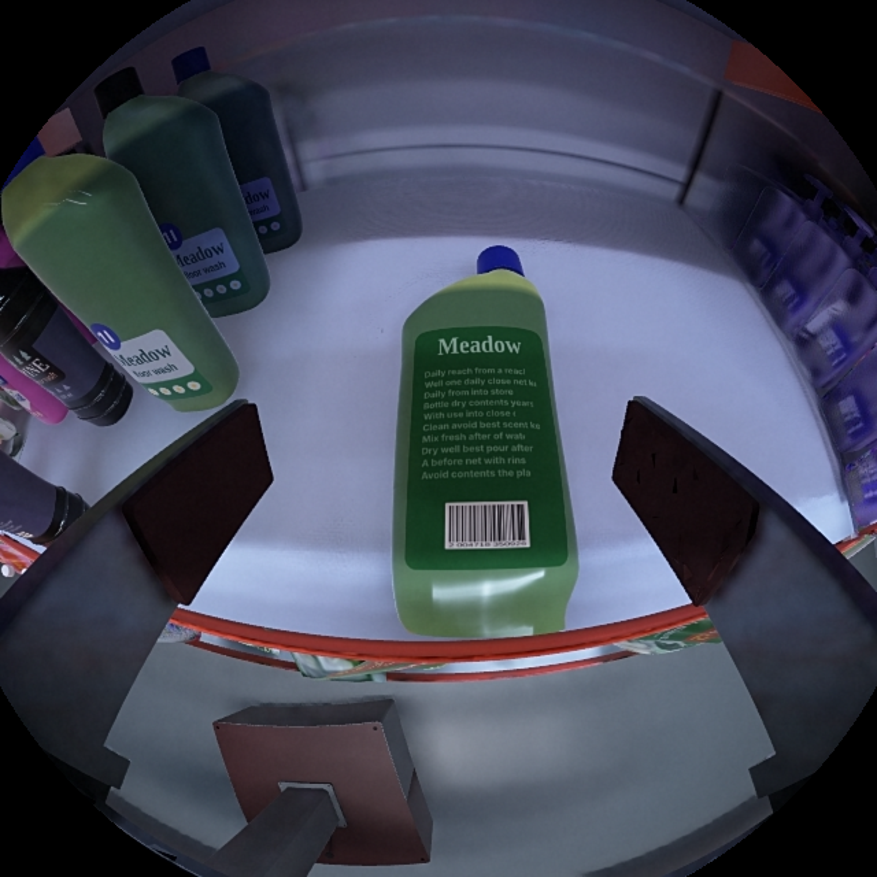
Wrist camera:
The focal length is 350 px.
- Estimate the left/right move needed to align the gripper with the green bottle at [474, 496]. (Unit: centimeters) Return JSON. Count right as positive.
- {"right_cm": 1.3}
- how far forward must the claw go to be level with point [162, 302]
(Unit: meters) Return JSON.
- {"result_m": 0.069}
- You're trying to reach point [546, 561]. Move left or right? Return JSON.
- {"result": "right"}
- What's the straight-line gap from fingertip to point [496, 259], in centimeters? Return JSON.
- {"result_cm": 16.9}
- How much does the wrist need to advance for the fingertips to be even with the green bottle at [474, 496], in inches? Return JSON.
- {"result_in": 1.6}
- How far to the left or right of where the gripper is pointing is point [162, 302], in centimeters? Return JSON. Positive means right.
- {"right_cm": -13.7}
